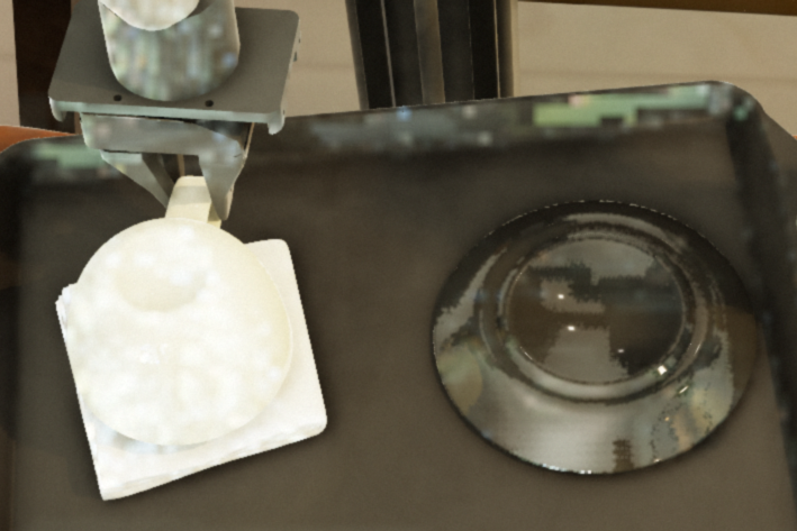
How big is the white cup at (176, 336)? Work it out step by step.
Physical span ≈ 10.2 cm
Opposite edges: (110, 239), (238, 427)
Span in pixels = √((238 − 110)² + (427 − 239)²) = 227 px
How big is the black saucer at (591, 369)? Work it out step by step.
Physical span ≈ 15.3 cm
Opposite edges: (433, 337), (756, 337)
Span in pixels = 756 − 433 = 323 px
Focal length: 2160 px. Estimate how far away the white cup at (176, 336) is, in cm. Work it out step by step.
Distance = focal length × physical span / span in pixels = 2160 × 10.2 / 227 = 97.1 cm
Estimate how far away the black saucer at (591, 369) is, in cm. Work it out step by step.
Distance = focal length × physical span / span in pixels = 2160 × 15.3 / 323 = 102.3 cm
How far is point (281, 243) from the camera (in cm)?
105.0
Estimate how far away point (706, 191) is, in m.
1.08
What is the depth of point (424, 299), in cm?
104.7
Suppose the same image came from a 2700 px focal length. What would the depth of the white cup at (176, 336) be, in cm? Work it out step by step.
Distance = focal length × physical span / span in pixels = 2700 × 10.2 / 227 = 121.3 cm
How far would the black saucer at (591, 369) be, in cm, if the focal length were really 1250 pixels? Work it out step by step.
Distance = focal length × physical span / span in pixels = 1250 × 15.3 / 323 = 59.2 cm
